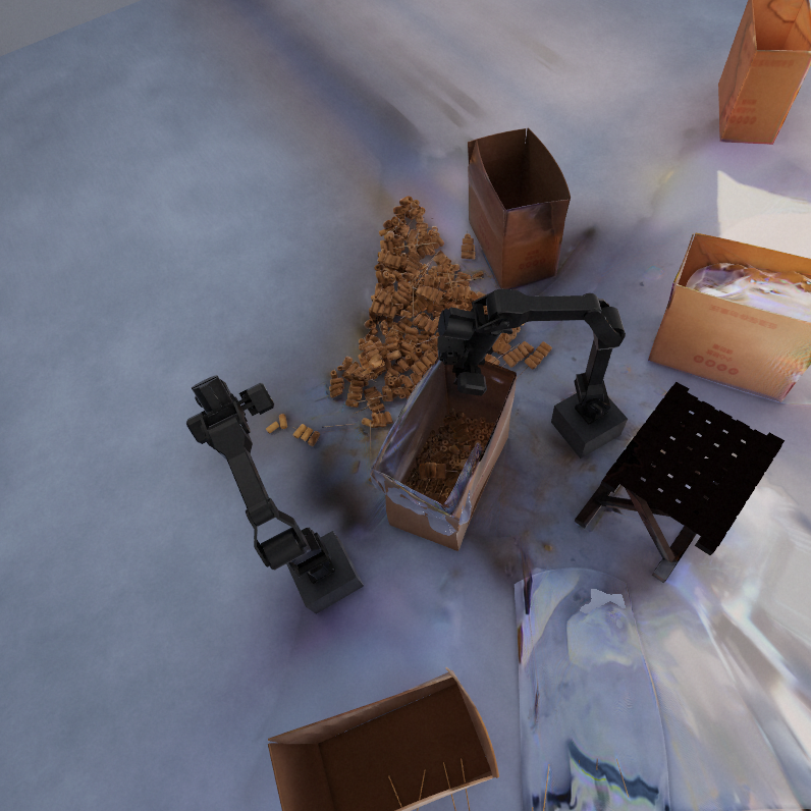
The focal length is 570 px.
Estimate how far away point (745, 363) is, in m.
1.535
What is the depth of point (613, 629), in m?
1.373
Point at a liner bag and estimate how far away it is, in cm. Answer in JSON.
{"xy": [401, 447], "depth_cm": 137.8}
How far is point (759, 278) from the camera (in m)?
1.470
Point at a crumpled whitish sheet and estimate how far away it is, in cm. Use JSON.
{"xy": [563, 723], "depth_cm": 128.3}
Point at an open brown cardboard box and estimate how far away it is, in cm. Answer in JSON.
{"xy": [342, 788], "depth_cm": 127.2}
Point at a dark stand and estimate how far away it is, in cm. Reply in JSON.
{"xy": [715, 510], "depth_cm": 117.5}
